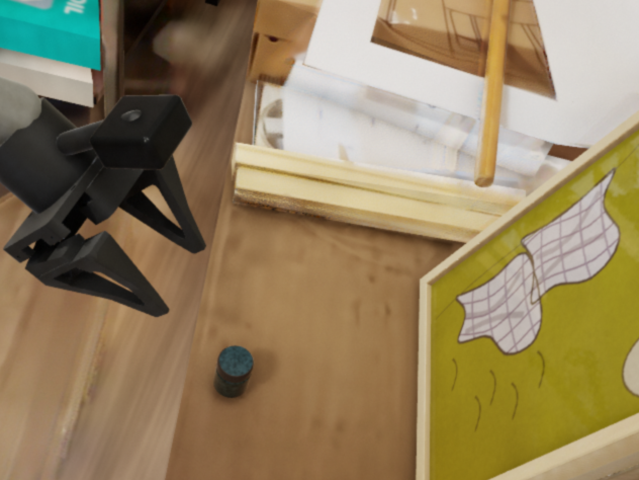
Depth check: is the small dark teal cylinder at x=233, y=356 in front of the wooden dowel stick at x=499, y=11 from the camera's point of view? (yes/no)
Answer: yes
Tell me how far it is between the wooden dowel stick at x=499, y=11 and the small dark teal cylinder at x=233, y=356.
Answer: 388 mm
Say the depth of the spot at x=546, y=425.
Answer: 514 mm
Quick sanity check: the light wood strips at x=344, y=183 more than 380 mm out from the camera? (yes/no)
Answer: yes
